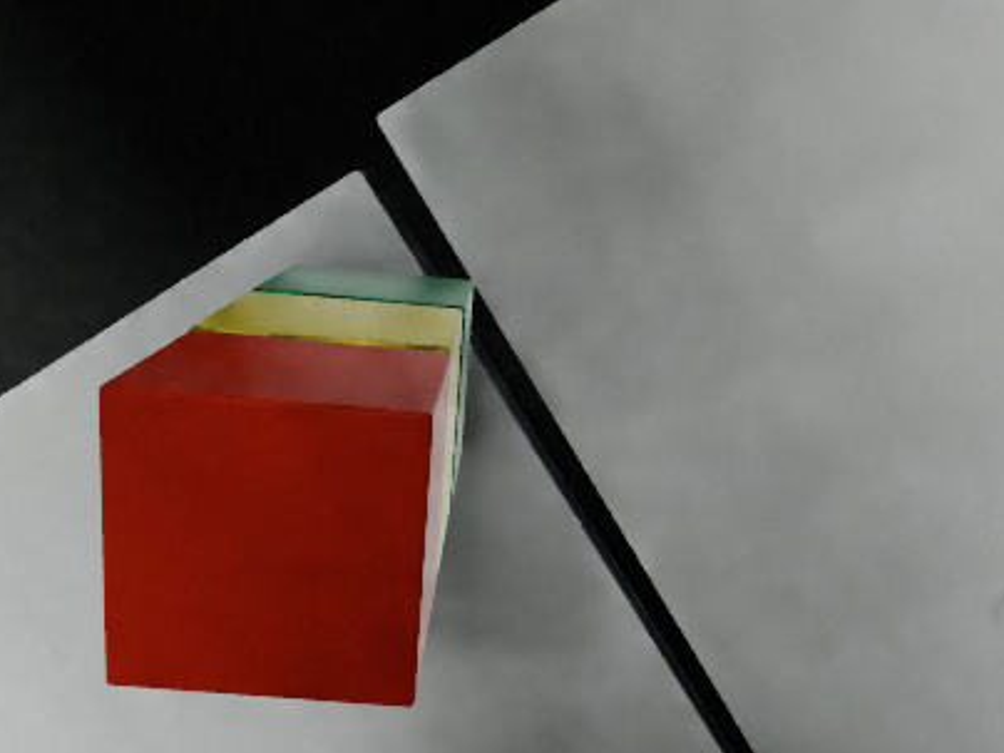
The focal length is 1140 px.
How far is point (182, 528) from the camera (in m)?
0.174
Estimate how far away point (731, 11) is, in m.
0.292
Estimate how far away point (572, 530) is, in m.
0.334
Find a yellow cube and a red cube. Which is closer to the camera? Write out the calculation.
Yellow cube: at (366, 321), depth ≈ 23.5 cm
Red cube: at (262, 443), depth ≈ 17.0 cm
Comparison: 17.0 < 23.5
Closer to the camera: red cube
